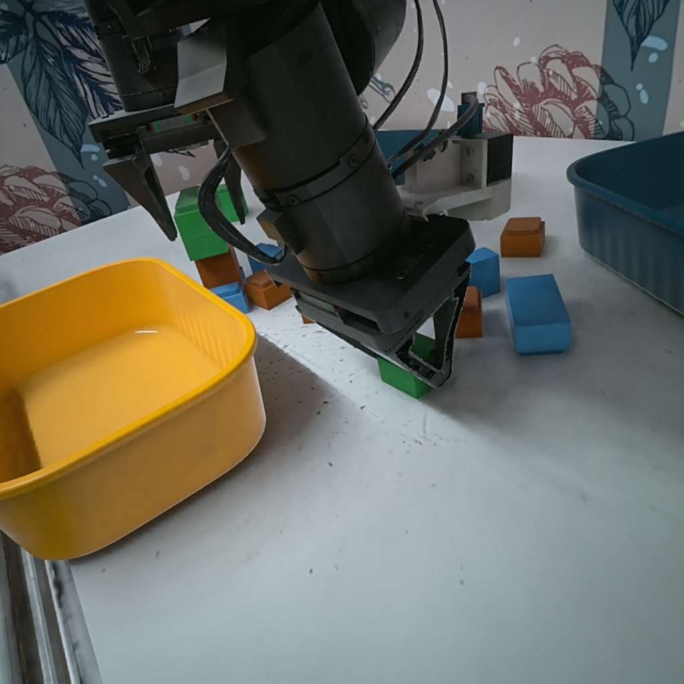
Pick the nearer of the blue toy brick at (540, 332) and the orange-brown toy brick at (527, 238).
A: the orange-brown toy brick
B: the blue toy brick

B

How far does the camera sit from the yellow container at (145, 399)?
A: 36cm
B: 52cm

A

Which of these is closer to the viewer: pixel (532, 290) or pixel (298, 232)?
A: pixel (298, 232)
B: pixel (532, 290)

A

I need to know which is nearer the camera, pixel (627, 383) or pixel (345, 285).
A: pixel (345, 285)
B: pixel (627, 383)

A

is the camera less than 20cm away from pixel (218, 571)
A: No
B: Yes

A

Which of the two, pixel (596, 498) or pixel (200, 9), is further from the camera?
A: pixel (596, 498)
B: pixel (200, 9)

A

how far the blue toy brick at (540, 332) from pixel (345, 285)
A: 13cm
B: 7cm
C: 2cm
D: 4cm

A

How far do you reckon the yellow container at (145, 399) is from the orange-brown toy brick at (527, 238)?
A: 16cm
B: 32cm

B

